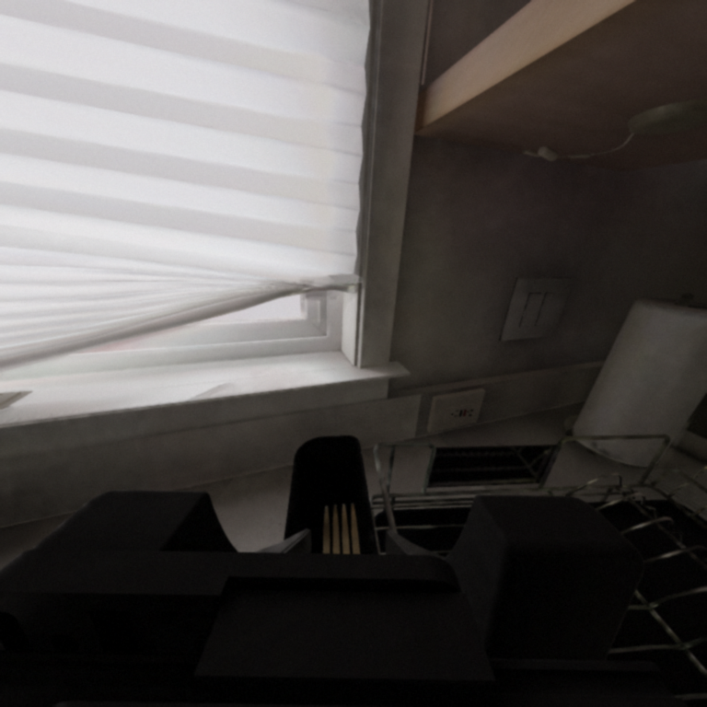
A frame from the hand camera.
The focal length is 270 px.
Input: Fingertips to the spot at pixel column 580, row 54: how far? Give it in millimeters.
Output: 342 mm
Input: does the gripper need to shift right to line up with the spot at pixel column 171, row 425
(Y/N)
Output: N
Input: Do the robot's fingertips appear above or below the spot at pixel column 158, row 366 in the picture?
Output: Below
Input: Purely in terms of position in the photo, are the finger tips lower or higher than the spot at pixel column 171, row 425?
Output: Lower
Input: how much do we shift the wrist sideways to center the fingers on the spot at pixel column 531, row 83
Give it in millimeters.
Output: Right by 148 mm
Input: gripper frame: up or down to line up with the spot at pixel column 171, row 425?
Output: Down
